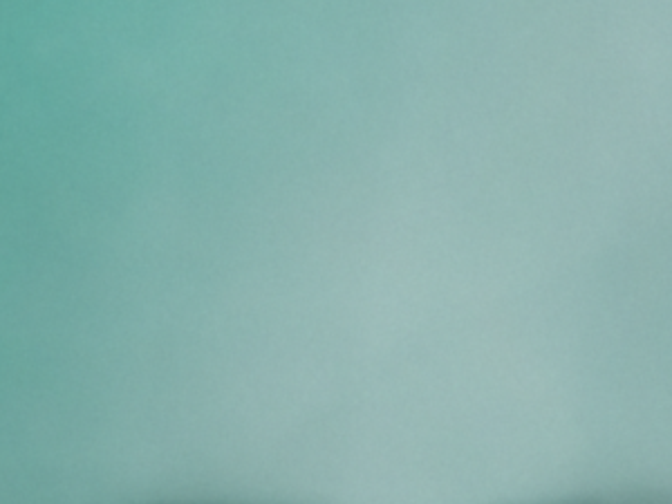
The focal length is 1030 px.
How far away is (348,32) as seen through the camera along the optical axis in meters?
0.192

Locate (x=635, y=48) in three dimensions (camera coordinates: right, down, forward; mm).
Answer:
(55, -38, 185)

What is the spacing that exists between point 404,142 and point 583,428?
0.059 meters

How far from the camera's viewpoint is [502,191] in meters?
0.179

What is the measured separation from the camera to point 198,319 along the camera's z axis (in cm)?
17.8

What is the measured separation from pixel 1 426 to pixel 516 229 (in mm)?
92

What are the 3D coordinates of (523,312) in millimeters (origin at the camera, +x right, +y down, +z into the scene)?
(32, 10, 173)

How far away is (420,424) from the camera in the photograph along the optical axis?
16.9cm

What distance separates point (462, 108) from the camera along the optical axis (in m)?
0.185

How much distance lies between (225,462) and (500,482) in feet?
0.148

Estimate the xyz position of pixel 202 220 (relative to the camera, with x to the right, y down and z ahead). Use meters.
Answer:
(-0.023, -0.005, 0.183)

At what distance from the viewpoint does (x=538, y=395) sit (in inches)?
6.62

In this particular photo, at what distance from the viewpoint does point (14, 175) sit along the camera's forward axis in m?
0.189

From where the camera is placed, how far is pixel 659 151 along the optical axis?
17.9 centimetres

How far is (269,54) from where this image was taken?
192mm
